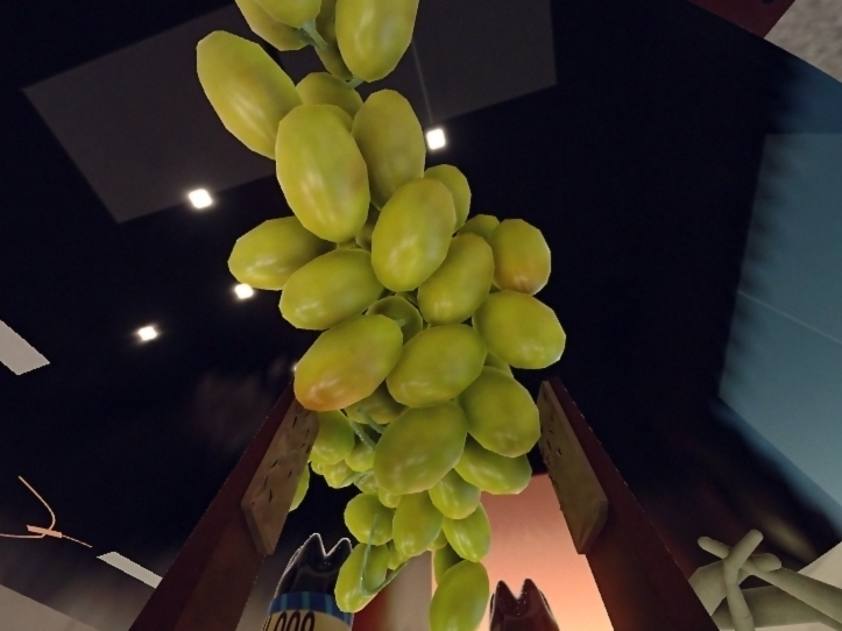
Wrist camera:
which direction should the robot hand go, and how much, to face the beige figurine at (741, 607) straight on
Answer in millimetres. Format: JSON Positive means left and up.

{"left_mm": -250, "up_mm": -250}

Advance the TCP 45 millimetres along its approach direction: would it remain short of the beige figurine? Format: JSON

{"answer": false}

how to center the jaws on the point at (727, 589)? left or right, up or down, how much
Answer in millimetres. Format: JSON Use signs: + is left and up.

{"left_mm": -244, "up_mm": -245}

